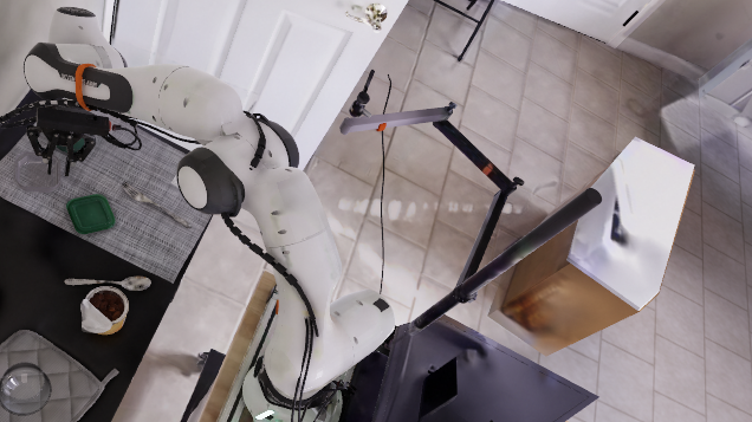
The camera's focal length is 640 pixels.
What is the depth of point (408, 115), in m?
1.29
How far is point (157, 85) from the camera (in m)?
1.02
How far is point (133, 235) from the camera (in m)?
1.43
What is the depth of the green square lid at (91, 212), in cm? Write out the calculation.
Actual size: about 8.7 cm
Endpoints: (71, 218), (111, 208)
Size in the image = sqrt((111 - 71)^2 + (218 - 208)^2) = 41 px
Depth = focal length * actual size / size in the image = 640 * 8.7 / 41 = 135.8 cm
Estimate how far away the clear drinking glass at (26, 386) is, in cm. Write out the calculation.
Actual size: about 9.5 cm
Endpoints: (13, 413), (37, 365)
Size in the image = sqrt((37 - 13)^2 + (413 - 365)^2) = 54 px
Depth = focal length * actual size / size in the image = 640 * 9.5 / 54 = 112.6 cm
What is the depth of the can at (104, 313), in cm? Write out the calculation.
Actual size: about 10.2 cm
Endpoints: (104, 286), (104, 335)
Size in the image = 335 - 286 = 49 px
Depth = focal length * actual size / size in the image = 640 * 10.2 / 49 = 133.2 cm
